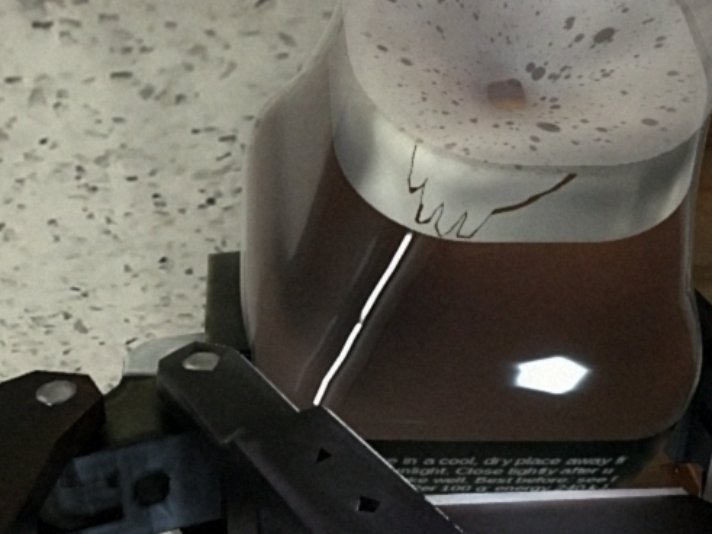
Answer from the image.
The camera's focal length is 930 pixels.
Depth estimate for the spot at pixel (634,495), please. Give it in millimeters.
~103 millimeters
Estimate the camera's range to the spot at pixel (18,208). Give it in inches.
~8.0 inches
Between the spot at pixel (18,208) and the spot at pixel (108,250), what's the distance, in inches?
~0.9 inches
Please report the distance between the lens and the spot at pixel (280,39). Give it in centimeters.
~18.3 centimeters
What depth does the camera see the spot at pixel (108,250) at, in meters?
~0.216 meters
